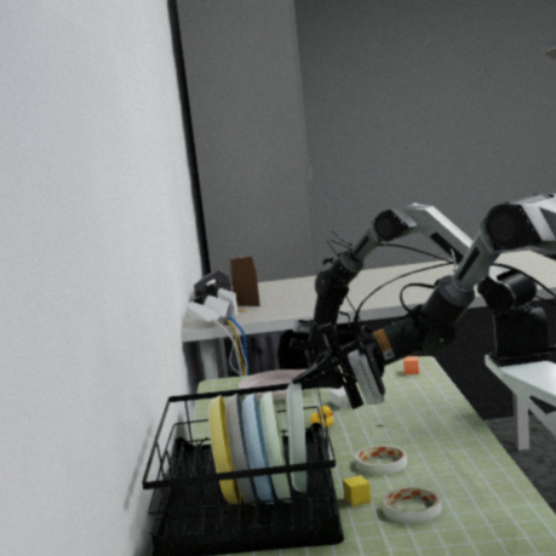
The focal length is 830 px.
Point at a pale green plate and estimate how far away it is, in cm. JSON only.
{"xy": [298, 423], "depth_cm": 126.7}
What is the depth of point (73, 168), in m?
1.157
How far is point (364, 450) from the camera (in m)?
1.522
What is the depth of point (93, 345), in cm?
116.2
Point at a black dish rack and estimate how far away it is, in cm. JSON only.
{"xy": [181, 397], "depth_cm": 161.4}
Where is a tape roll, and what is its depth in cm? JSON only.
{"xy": [424, 516], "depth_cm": 126.9}
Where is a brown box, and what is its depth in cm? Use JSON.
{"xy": [247, 297], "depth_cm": 254.0}
